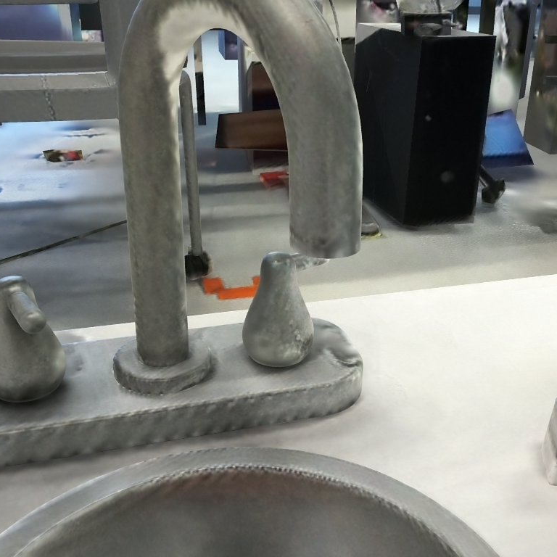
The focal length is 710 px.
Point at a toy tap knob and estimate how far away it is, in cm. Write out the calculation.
Location: (23, 359)
Edge pixels: (18, 402), (34, 295)
Size in pixels = sqrt((34 - 18)**2 + (402 - 295)**2) = 108 px
Physical size ~ 3.8 cm
Distance = focal length * physical size / size in pixels = 710 * 3.8 / 108 = 25.0 cm
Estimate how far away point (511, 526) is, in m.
0.219
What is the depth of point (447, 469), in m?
0.244
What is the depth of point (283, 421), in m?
0.266
